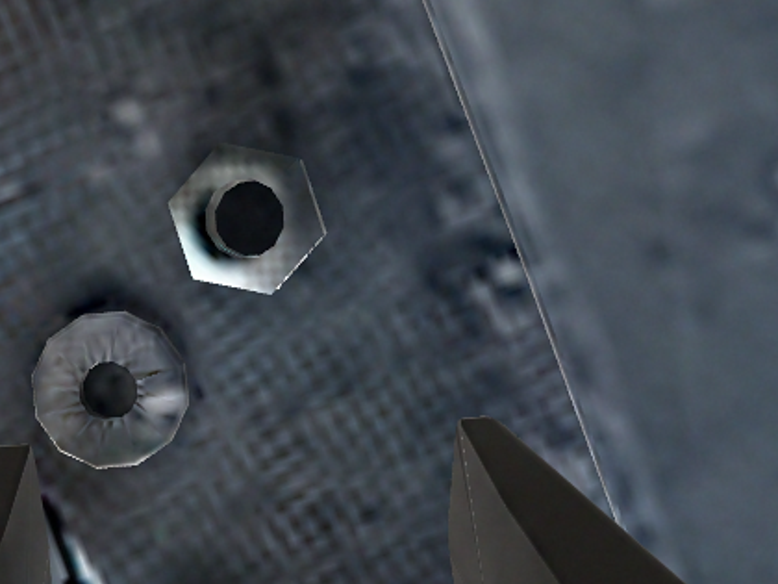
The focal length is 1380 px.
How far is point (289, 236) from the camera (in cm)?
15.4
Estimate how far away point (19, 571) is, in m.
0.098
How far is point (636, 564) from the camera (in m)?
0.082
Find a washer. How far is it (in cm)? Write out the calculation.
Position in the image: (65, 377)
Edges: (47, 433), (174, 345)
Size in pixels = √((174 - 47)² + (433 - 345)²) = 155 px
Real size ≈ 1.9 cm
Distance = focal length · real size / size in pixels = 1380 · 1.9 / 155 = 16.9 cm
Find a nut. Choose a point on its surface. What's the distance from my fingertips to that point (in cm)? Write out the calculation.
Where the fingertips would meet: pixel (247, 489), depth ≈ 11.3 cm
Nut: pixel (254, 167), depth ≈ 15.3 cm
Forward = object depth - fingertip depth = 15.3 - 11.3 = 4.0 cm
Right of the fingertips ≈ 0.1 cm
Down from the fingertips ≈ -3.1 cm
Total distance = √(forward² + right² + down²) = √(4.0² + 0.1² + (-3.1)²) = 5.1 cm
